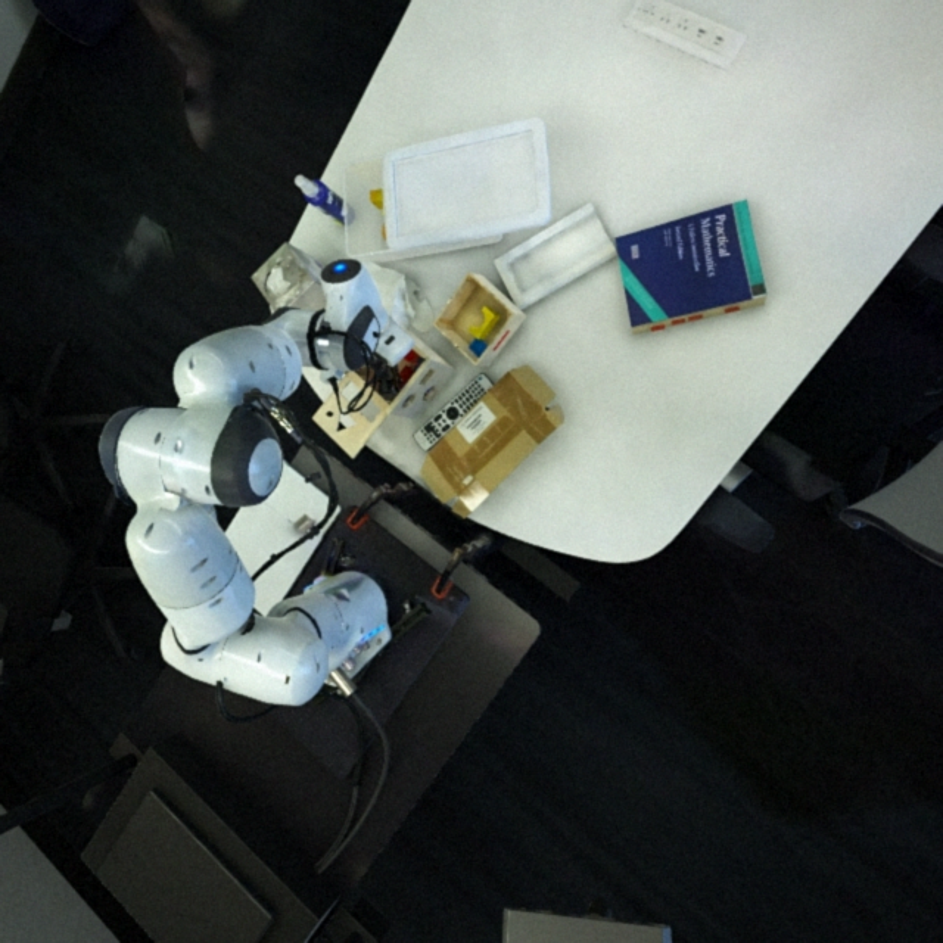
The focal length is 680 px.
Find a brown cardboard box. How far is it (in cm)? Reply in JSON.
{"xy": [500, 435], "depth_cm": 133.8}
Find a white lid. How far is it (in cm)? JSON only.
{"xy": [538, 261], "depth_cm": 137.1}
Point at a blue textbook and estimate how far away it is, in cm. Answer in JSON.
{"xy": [677, 252], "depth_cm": 125.9}
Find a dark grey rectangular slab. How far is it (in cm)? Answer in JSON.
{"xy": [156, 870], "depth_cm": 134.9}
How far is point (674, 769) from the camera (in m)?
2.006
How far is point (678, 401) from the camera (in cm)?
129.8
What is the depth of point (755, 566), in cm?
194.5
